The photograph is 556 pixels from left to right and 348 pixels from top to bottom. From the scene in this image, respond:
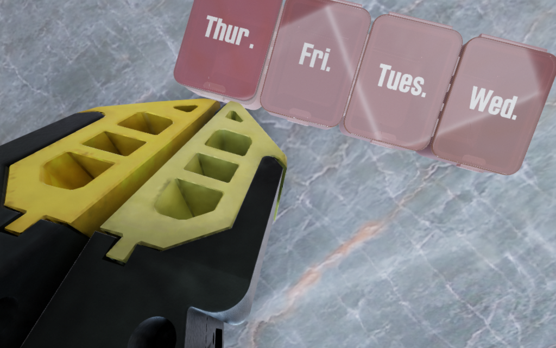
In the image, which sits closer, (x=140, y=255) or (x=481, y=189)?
(x=140, y=255)

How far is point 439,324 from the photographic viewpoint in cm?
11.1

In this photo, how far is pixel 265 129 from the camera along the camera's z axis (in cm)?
11.0

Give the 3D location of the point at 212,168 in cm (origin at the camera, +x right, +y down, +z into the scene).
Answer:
(-1.7, -0.1, 6.6)

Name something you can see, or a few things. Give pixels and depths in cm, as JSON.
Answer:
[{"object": "dark red pill organizer", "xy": [390, 70], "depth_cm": 8.1}]

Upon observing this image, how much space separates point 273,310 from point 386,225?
6.3cm

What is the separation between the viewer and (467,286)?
108mm

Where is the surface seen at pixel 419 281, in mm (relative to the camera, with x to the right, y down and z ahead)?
(60, 46, 110)

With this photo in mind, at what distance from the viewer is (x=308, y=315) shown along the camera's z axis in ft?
0.379

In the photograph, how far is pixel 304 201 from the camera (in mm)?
111

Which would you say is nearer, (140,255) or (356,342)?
(140,255)

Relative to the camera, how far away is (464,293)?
0.109 m

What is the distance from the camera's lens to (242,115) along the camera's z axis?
80 mm

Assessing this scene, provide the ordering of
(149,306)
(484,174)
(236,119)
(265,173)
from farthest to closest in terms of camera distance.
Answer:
(484,174) → (236,119) → (265,173) → (149,306)

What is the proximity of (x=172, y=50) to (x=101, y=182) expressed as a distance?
83mm

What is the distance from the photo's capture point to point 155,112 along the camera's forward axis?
7.4 cm

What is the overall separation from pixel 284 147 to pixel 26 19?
12.9 centimetres

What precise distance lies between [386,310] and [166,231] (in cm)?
10.8
